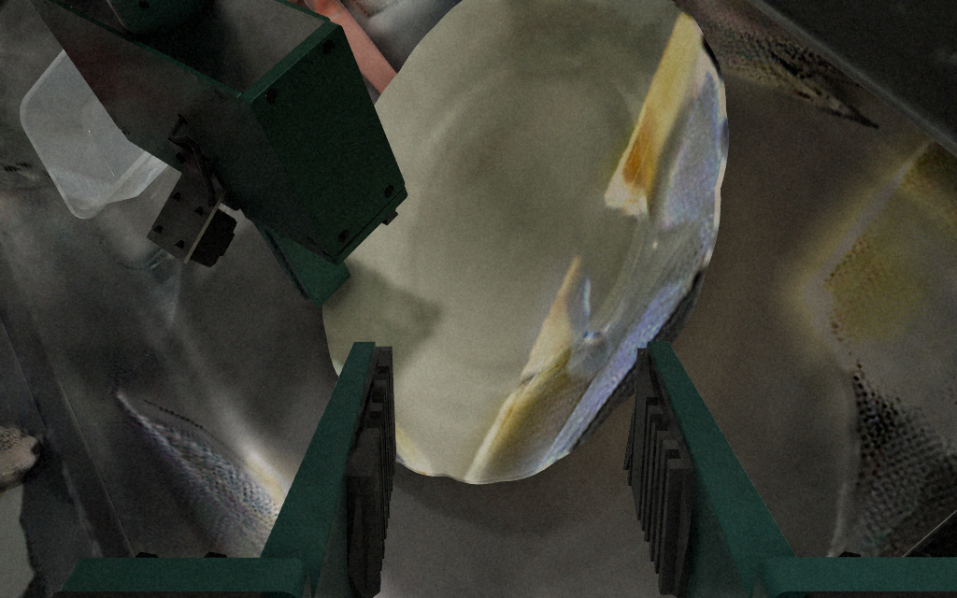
Input: you're the gripper. is pixel x=336, y=92 less than 30 cm from your fingertips? Reply YES or NO.
Output: YES
Input: How far away from the viewer does pixel x=601, y=264 sit?
Output: 40.5 cm
Input: how far r the fingers from pixel x=348, y=16
Output: 41.2 cm
Input: For alignment with pixel x=601, y=264, what lateral step should the arm take?
Output: 4.5 cm to the right
